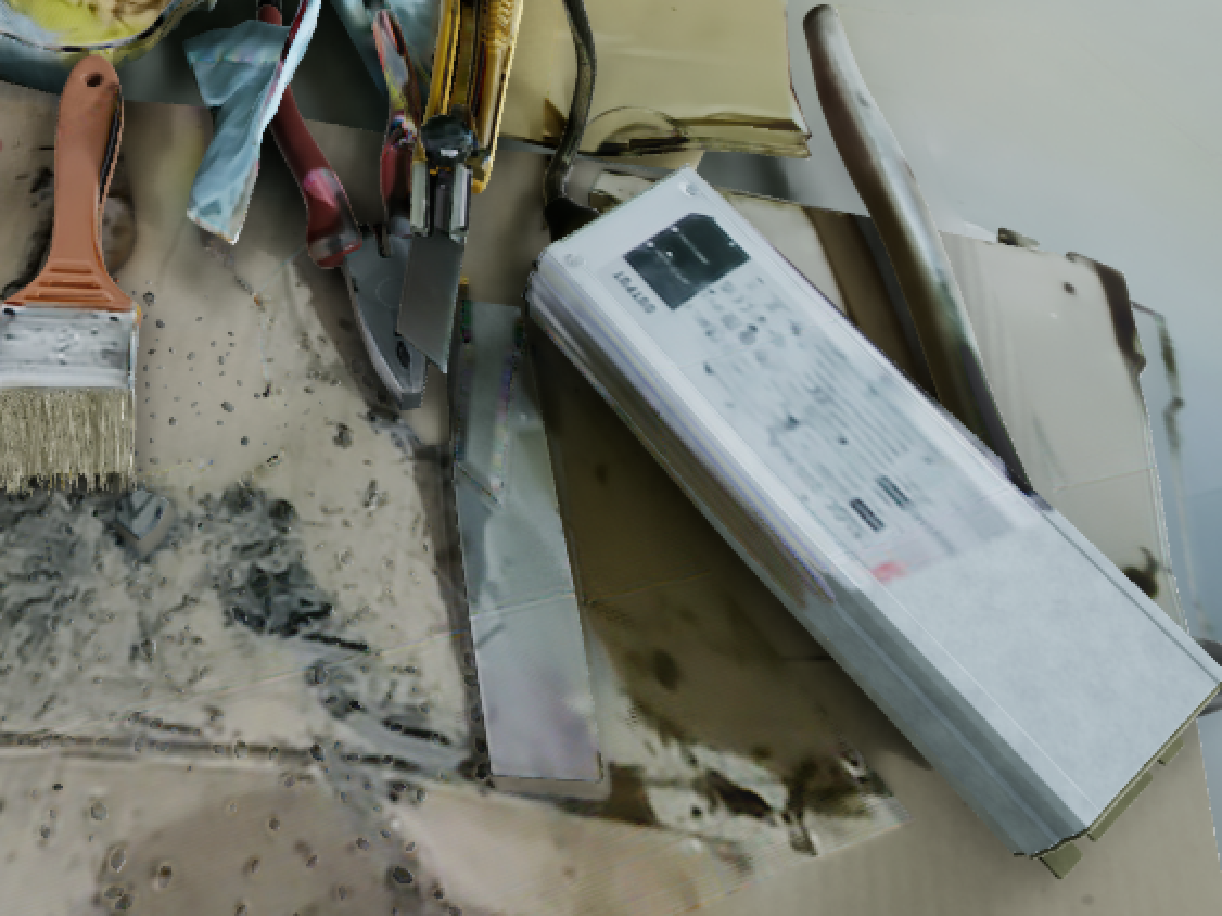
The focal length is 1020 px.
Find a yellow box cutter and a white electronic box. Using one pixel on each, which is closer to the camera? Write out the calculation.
Yellow box cutter: at (437, 189), depth ≈ 32.6 cm
White electronic box: at (825, 487), depth ≈ 28.3 cm
Compare the depths: 28.3 < 32.6
Closer to the camera: white electronic box
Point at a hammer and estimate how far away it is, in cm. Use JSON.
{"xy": [834, 77], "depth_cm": 39.5}
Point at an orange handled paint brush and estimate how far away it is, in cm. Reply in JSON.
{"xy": [74, 415], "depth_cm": 29.5}
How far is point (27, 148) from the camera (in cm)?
34.3
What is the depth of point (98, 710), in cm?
26.7
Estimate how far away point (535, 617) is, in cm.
29.6
